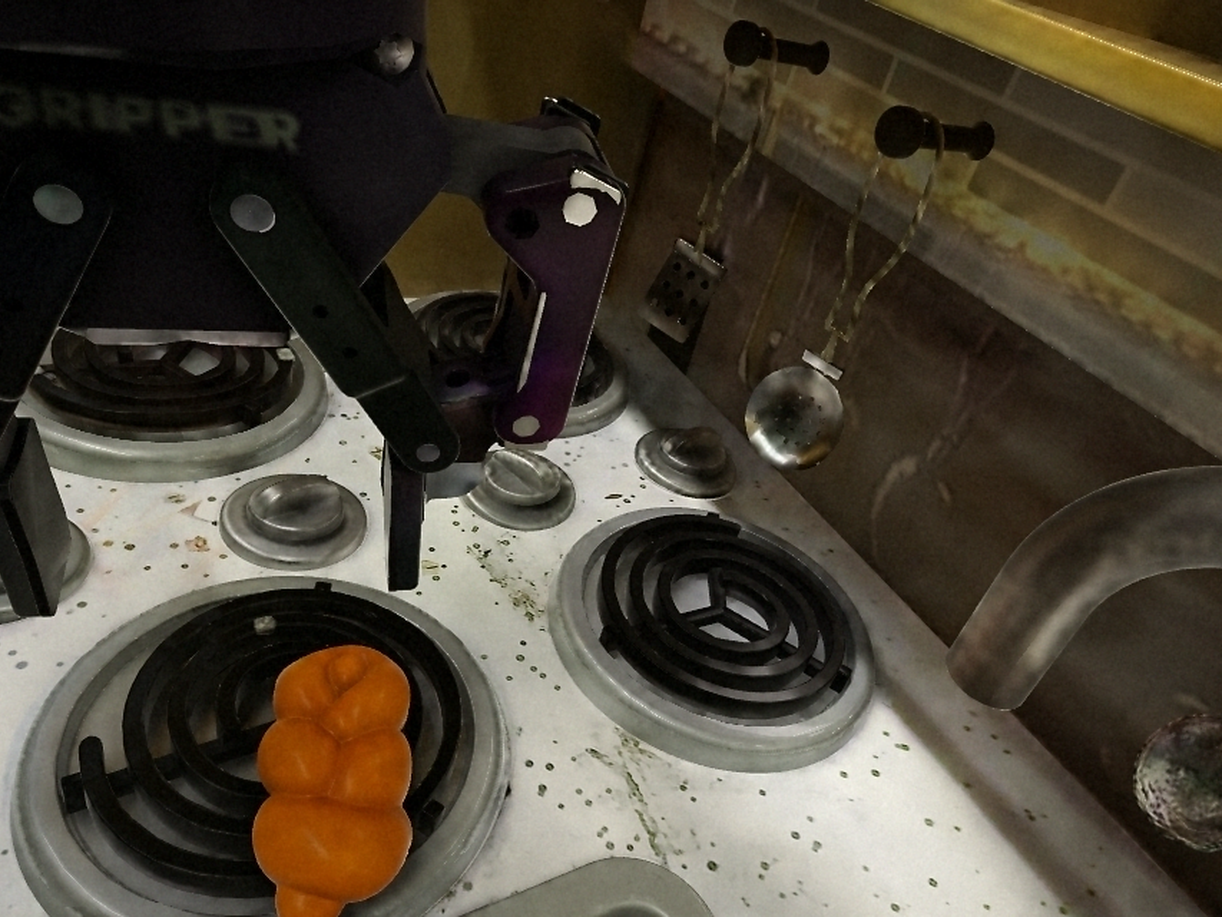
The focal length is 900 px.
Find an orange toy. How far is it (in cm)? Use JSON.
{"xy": [324, 837], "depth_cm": 21.7}
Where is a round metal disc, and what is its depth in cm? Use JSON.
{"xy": [1205, 785], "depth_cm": 26.4}
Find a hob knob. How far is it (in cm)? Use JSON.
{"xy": [520, 476], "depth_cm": 39.7}
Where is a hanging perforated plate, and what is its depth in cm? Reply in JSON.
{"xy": [685, 251], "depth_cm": 42.5}
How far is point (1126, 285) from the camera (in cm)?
29.4
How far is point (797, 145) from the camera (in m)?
0.41
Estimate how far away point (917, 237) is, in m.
0.36
